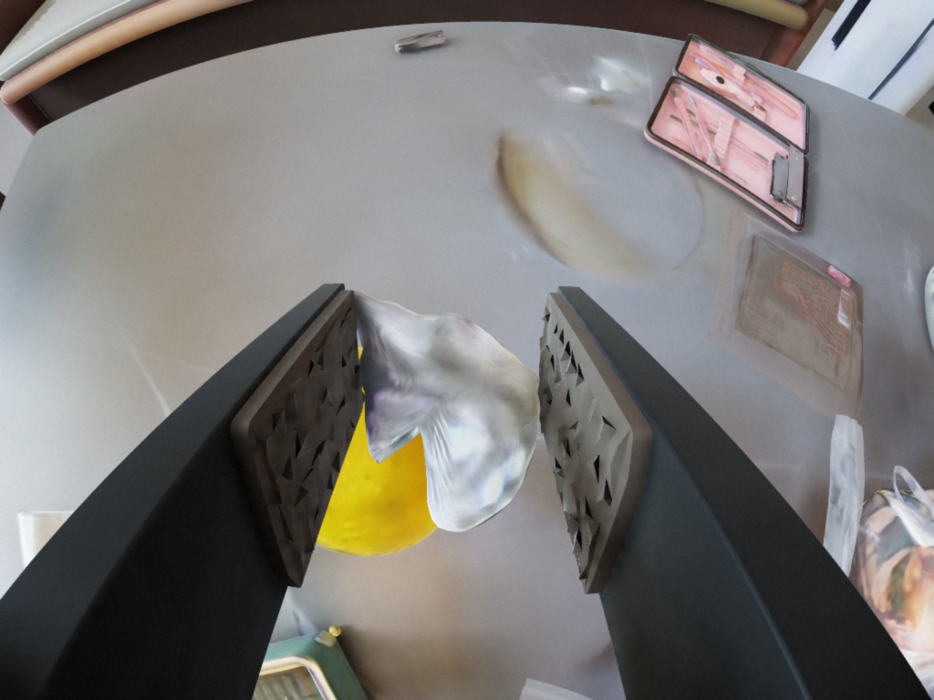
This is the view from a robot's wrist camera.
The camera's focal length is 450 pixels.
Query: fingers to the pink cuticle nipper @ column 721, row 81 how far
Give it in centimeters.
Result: The pink cuticle nipper @ column 721, row 81 is 42.3 centimeters away.
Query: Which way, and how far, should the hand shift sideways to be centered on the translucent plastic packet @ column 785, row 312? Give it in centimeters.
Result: For the translucent plastic packet @ column 785, row 312: 22.7 centimeters to the right.
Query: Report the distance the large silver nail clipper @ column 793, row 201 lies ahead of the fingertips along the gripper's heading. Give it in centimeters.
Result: I'd say 22.0 centimeters.
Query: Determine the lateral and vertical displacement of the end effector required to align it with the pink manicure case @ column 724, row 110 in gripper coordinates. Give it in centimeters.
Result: To line the gripper up with the pink manicure case @ column 724, row 110 in its own frame, it should move 23.6 centimeters to the right and 10.5 centimeters up.
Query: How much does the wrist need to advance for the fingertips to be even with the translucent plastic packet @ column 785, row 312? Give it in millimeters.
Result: I'd say 166 millimeters.
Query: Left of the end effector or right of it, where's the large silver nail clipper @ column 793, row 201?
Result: I'm going with right.
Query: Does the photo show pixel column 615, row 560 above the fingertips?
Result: No.
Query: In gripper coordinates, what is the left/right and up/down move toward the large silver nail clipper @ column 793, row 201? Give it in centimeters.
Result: The sideways and vertical offset from the gripper's axis to the large silver nail clipper @ column 793, row 201 is 26.5 centimeters to the right and 3.2 centimeters up.
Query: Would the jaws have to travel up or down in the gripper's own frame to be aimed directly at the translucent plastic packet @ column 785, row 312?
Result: In the gripper frame, pointing straight at the translucent plastic packet @ column 785, row 312 requires the gripper to move down.
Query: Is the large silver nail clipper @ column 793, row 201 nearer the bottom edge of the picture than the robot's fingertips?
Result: No.
